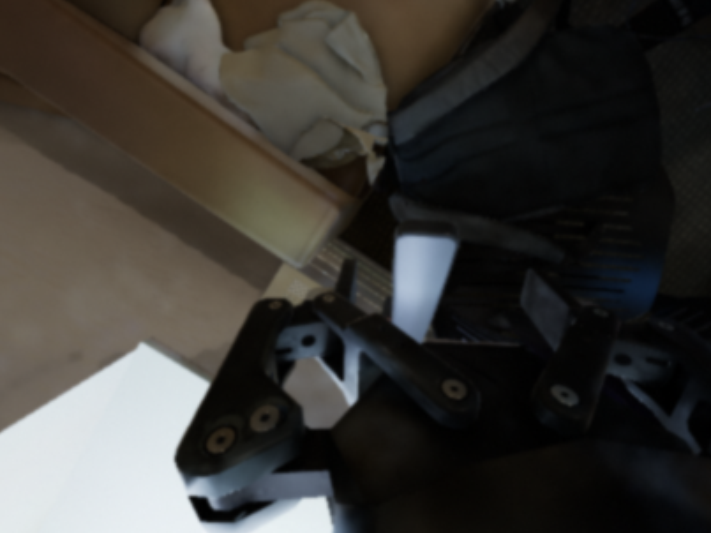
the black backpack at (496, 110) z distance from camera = 50.1cm
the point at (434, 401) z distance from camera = 7.1cm
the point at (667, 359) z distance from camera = 9.9cm
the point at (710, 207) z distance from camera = 94.6cm
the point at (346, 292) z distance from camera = 12.6cm
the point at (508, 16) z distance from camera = 80.5cm
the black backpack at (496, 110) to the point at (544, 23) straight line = 15.1cm
